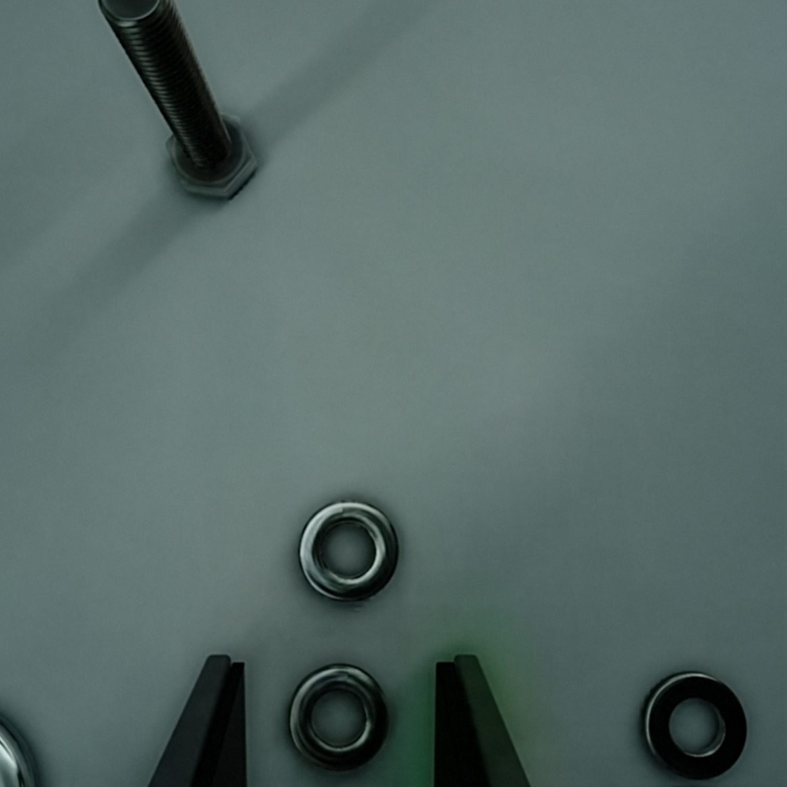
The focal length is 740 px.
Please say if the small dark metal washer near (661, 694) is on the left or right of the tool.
right
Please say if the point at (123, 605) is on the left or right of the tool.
left
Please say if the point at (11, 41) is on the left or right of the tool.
left
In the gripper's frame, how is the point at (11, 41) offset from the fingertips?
left 7.2 cm, then up 12.9 cm, then forward 4.9 cm
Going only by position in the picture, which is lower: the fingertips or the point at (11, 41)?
the fingertips
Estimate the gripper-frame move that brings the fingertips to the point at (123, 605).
left 4.4 cm, then up 1.4 cm, then forward 2.1 cm
